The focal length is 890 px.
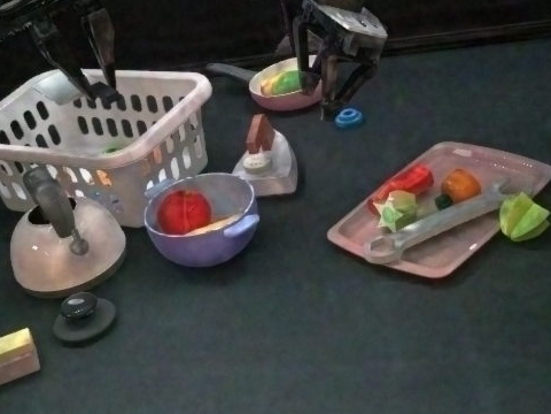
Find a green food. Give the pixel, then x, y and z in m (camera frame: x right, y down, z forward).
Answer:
[528,214], at (0.238, 0.007, 0.829)

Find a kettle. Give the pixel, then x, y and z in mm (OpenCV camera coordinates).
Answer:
(82, 236), at (-198, 30, 911)

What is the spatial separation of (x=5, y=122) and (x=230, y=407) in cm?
54.9

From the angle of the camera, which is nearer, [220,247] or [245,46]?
[220,247]

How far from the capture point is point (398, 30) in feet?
4.157

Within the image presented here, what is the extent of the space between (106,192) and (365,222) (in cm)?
28.9

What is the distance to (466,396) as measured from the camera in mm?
694

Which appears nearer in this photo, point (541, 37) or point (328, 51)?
point (328, 51)

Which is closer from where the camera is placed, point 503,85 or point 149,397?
point 149,397

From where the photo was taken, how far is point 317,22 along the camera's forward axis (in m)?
0.921

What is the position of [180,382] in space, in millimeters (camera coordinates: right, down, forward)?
(-83, 154, 777)

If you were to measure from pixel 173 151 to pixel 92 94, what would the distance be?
5.61 inches

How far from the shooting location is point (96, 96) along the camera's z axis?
0.908 metres

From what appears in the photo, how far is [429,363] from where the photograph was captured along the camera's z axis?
2.402 ft

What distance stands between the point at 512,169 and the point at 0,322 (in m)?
0.559

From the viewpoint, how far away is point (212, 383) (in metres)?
0.767

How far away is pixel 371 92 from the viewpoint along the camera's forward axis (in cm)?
117.6

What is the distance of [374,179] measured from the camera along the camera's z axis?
0.991 m

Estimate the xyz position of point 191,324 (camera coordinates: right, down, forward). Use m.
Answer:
(-0.080, 0.112, 0.842)
